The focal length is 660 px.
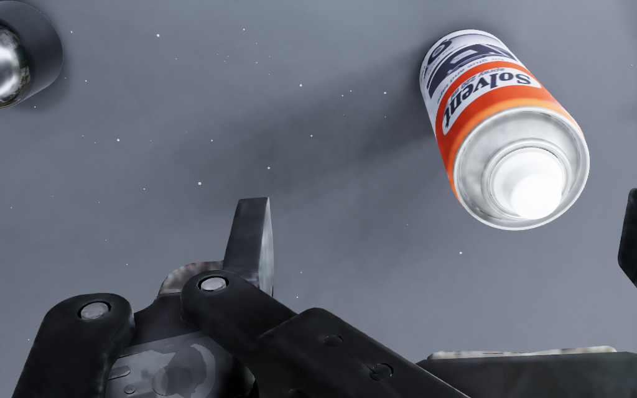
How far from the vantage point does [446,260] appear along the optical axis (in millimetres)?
428

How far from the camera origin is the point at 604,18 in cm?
35.8

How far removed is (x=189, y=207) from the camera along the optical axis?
16.60 inches

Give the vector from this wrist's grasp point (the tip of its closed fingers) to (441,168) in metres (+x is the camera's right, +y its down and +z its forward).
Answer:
(0.045, -0.020, 0.229)

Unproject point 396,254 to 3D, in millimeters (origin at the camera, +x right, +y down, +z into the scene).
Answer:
(51, 36, 428)

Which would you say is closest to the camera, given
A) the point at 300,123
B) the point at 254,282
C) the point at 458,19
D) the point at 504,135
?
the point at 254,282

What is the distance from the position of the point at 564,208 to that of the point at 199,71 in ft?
0.733

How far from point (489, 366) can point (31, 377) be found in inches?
2.57

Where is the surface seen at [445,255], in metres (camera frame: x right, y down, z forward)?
(0.082, 0.037, 0.427)

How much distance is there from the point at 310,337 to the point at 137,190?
0.347 meters

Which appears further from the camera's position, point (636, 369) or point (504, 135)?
point (504, 135)

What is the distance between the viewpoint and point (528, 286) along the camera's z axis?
17.06 inches

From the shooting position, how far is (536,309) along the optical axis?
1.445 feet

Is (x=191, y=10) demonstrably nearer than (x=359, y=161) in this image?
Yes

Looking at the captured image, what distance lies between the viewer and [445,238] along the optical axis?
0.421m

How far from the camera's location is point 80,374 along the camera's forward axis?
0.093 metres

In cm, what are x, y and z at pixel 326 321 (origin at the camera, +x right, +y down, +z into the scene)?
(0.1, 1.8, 9.5)

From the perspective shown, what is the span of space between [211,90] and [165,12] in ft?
0.165

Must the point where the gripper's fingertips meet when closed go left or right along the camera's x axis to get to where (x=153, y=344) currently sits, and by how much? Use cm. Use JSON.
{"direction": "left", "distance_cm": 5.8}

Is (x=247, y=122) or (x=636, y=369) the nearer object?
(x=636, y=369)

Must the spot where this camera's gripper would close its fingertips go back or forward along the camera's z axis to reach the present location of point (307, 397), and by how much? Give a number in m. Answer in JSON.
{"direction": "back", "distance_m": 0.075}

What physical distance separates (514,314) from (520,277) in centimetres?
3.0

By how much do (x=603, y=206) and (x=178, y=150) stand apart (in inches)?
10.38

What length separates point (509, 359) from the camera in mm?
97

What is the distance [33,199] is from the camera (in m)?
0.426

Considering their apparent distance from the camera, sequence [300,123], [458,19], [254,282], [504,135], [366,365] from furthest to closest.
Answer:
[300,123] → [458,19] → [504,135] → [254,282] → [366,365]

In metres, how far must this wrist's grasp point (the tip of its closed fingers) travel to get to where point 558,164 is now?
0.084
